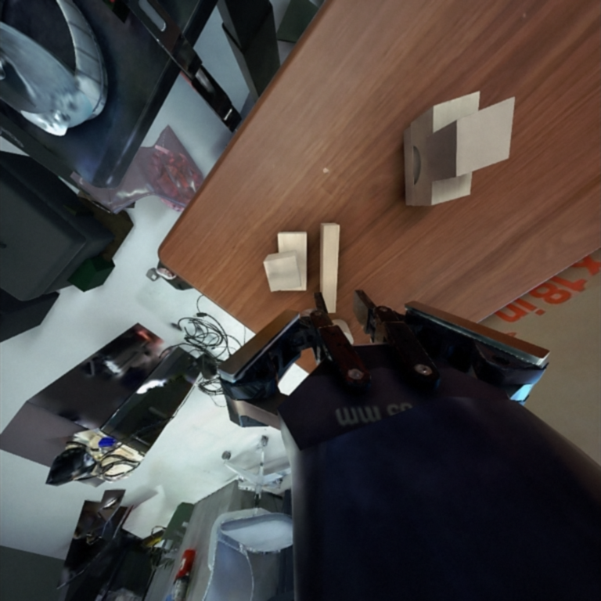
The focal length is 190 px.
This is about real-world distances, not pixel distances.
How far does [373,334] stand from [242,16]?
505 mm

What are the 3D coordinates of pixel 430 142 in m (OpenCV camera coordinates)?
(0.088, -0.107, 0.131)

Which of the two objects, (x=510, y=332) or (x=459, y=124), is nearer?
(x=459, y=124)

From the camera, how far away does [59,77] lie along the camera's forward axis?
0.153 m

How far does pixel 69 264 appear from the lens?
2.679 ft

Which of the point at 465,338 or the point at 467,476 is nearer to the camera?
the point at 467,476

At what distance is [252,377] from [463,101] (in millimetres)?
210

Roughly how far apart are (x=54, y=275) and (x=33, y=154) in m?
0.438

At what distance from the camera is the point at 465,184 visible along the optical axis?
0.478 ft

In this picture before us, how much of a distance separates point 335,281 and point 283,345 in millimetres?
100

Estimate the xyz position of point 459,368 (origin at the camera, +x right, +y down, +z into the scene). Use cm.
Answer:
(8.3, 3.6, 10.1)

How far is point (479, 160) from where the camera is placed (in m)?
0.115

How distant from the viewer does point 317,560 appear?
0.106ft

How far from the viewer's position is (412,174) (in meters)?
0.169

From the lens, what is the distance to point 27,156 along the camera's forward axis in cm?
74.9

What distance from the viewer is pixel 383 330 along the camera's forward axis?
103 millimetres

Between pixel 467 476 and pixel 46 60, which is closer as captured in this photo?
pixel 467 476
